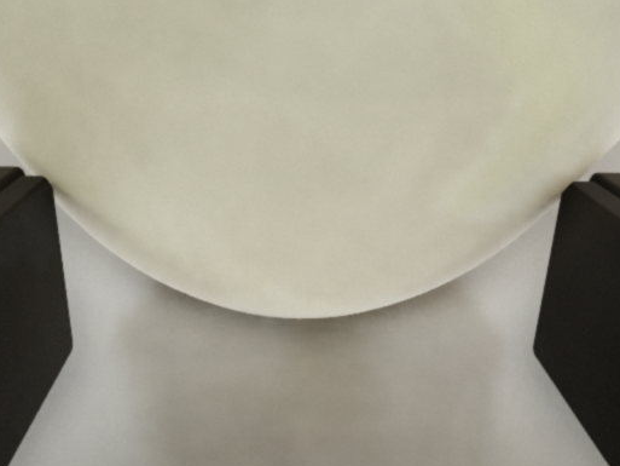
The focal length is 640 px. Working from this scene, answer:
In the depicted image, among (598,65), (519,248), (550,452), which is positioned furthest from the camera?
(519,248)

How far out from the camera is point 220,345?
3.60 inches

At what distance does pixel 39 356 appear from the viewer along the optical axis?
0.066 meters

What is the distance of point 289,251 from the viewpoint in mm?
64

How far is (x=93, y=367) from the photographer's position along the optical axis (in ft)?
0.290

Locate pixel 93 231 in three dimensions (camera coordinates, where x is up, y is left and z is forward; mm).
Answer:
(0, 26, 77)

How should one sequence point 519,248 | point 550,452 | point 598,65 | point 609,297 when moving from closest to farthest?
point 598,65 < point 609,297 < point 550,452 < point 519,248

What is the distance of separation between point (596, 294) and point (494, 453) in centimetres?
2.9

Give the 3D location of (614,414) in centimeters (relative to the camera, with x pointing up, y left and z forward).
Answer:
(-1.7, -2.8, 6.1)

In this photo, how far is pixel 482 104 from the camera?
42mm

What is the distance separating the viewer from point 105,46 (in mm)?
37

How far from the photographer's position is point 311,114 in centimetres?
4.1

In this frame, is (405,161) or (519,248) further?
(519,248)

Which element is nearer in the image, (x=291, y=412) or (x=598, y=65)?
(x=598, y=65)

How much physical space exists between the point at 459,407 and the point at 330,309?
0.023 meters

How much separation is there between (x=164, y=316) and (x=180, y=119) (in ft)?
0.184

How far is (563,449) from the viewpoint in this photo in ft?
0.276

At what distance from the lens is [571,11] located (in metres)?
0.036

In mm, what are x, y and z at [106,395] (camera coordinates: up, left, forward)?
(-22, 28, 86)

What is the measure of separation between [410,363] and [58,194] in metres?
0.052

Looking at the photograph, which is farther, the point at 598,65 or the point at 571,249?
the point at 571,249

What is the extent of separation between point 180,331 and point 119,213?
0.032 m
